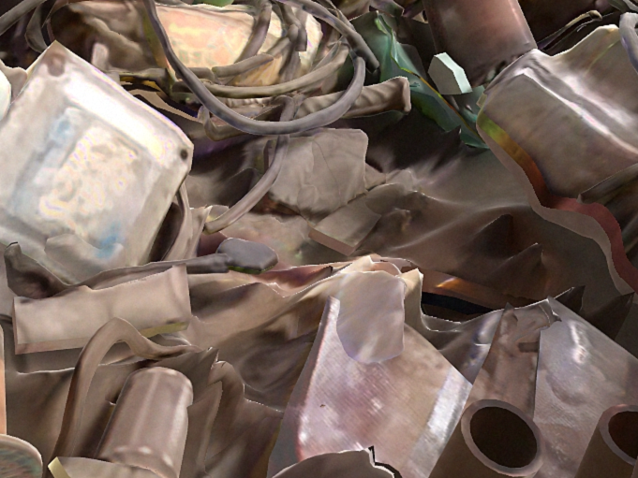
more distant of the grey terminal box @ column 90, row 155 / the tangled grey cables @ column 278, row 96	the tangled grey cables
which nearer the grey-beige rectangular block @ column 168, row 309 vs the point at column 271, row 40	the grey-beige rectangular block @ column 168, row 309
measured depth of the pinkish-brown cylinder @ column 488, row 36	57.1 cm
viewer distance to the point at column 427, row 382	33.3 cm
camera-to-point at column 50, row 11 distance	48.8 cm
